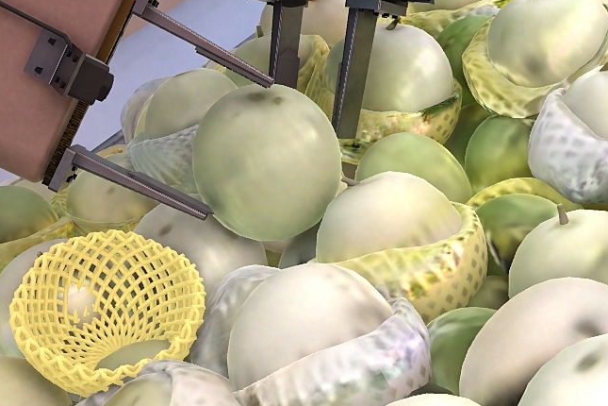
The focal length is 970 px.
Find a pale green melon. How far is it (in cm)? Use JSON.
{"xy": [266, 176], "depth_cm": 59.0}
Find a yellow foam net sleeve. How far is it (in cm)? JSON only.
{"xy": [185, 310], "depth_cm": 60.3}
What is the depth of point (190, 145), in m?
0.682
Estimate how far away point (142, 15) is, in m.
0.570
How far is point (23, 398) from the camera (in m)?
0.547
